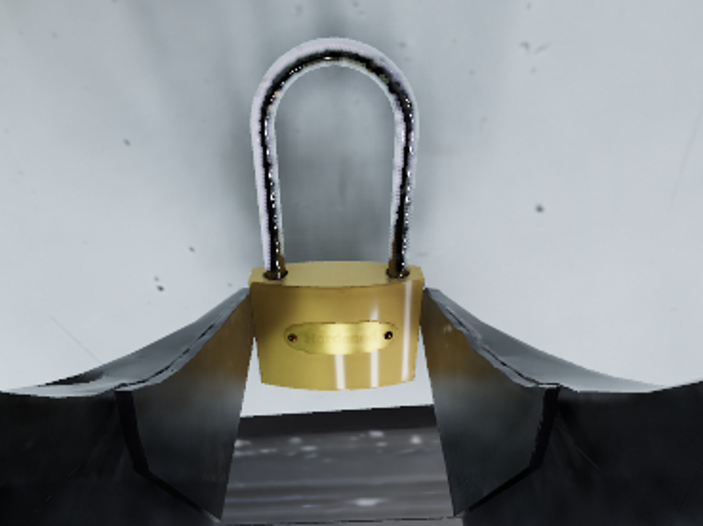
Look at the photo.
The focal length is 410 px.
Query: Jaw opening for the brass padlock at [370, 349] (cm)? Roughly is fine. Say it as you would aloud.
Result: Five centimetres
Query: The brass padlock at [370, 349] is how far from the camera (cm)? Roughly is fine. Say it as you would aloud.
Result: Fourteen centimetres
Query: What is the real-world size of the brass padlock at [370, 349] at its longest (cm)? Roughly is fine. Say it as you would aloud.
Result: Eleven centimetres
